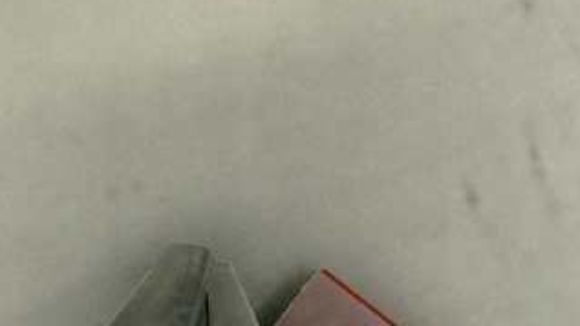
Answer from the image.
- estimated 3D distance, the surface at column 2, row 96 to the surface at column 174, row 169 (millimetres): 25
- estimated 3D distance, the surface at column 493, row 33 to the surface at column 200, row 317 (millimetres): 59
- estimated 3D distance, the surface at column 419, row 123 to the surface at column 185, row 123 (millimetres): 31
